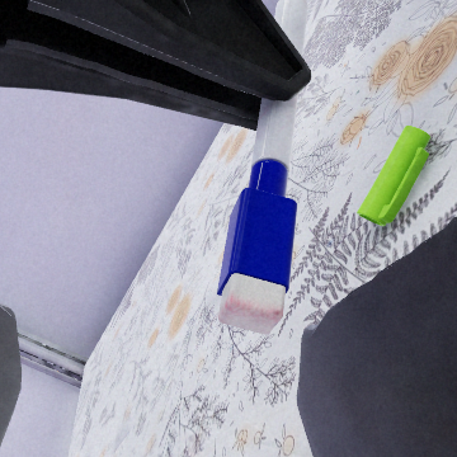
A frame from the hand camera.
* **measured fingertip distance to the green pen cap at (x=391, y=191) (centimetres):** 19.1
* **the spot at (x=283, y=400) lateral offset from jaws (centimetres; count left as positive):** -5.4
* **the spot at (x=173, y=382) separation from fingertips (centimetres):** 34.2
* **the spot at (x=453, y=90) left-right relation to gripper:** right
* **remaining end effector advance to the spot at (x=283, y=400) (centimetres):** 14.3
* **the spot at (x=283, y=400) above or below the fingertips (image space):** below
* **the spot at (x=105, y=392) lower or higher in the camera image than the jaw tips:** lower
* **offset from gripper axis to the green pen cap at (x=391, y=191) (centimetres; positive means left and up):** -9.5, -3.7
